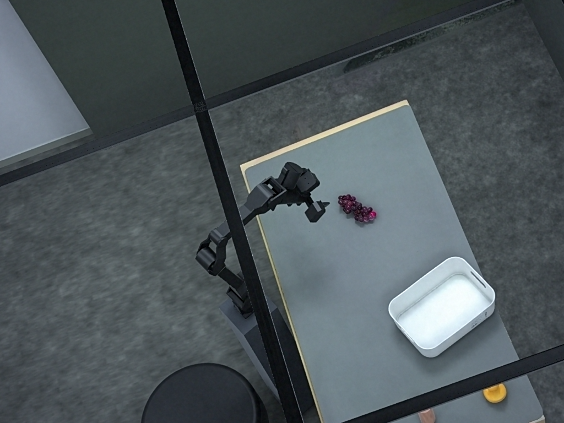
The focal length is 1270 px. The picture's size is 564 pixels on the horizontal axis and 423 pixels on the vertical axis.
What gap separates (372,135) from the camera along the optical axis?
4.298 m

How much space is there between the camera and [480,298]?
153.80 inches

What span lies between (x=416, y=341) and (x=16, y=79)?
217.4 centimetres

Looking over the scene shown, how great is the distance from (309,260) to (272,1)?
1351mm

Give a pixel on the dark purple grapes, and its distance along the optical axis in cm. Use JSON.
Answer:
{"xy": [352, 204], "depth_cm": 414.2}

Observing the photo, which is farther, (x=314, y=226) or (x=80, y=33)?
(x=80, y=33)

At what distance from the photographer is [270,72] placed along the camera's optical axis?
5.379 meters

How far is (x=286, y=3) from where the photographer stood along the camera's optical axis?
5053 millimetres

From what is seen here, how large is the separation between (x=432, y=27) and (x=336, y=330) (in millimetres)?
2069

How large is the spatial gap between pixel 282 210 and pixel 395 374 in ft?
2.344

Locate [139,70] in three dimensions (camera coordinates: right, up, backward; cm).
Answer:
(-57.7, 57.0, -514.5)

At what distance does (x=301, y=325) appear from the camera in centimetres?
400.1

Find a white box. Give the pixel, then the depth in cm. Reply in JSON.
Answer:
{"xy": [446, 315], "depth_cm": 390.3}

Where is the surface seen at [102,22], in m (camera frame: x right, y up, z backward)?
(-0.687, 0.723, -4.864)

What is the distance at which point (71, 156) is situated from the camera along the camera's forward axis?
2039mm

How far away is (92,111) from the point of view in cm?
527.1

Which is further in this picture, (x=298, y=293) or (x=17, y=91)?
(x=17, y=91)

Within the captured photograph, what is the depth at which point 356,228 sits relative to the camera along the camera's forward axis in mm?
4131

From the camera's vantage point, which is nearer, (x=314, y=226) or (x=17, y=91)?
(x=314, y=226)
